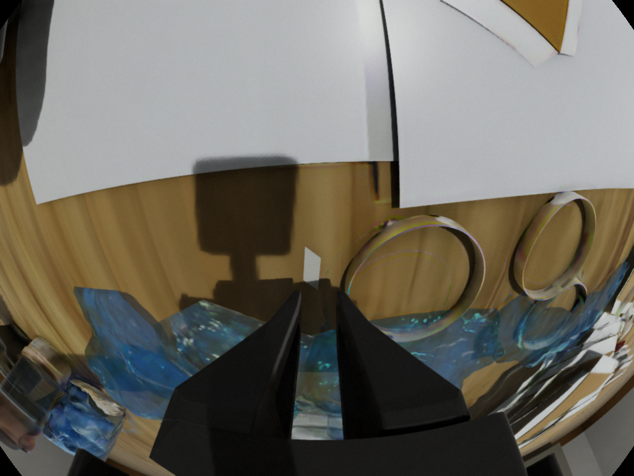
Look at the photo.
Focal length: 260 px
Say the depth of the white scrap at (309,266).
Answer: 12.9 centimetres.
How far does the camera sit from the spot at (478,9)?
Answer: 6.5 centimetres.
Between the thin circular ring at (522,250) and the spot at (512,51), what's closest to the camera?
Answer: The spot at (512,51).
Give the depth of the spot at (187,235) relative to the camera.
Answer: 12.3 centimetres.
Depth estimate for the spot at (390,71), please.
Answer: 8.6 centimetres.
